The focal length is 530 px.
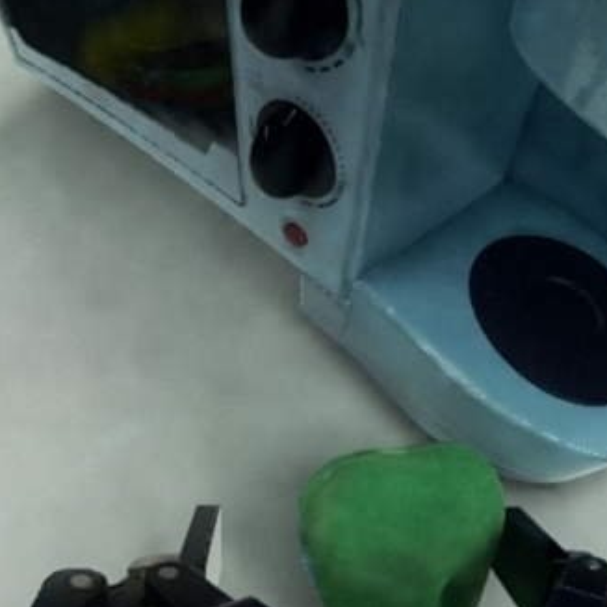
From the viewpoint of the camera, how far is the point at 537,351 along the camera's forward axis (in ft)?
0.615

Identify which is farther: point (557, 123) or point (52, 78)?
point (52, 78)

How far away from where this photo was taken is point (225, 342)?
234mm

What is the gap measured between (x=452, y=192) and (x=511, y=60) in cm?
6.2

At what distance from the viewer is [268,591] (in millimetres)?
173

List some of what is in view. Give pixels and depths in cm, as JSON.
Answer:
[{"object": "light blue toy appliance", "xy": [503, 175], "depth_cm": 24.8}, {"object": "green toy pear", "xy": [422, 565], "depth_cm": 12.9}]

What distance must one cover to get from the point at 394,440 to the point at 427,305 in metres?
0.057

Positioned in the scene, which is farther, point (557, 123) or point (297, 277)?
point (297, 277)

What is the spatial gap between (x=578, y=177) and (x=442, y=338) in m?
0.114

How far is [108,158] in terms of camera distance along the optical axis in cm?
31.0

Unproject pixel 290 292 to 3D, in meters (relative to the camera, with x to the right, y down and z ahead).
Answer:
(-0.006, -0.005, 0.252)

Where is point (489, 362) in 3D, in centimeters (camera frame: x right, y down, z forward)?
(6.7, 1.9, 18.4)

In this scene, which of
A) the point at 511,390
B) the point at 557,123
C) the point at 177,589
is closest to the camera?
the point at 177,589

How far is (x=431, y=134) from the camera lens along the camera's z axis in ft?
0.558

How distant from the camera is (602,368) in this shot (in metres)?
0.186

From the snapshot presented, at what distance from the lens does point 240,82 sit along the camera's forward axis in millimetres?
172

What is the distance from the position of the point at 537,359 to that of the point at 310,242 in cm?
9.5

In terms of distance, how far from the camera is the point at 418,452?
14.9cm
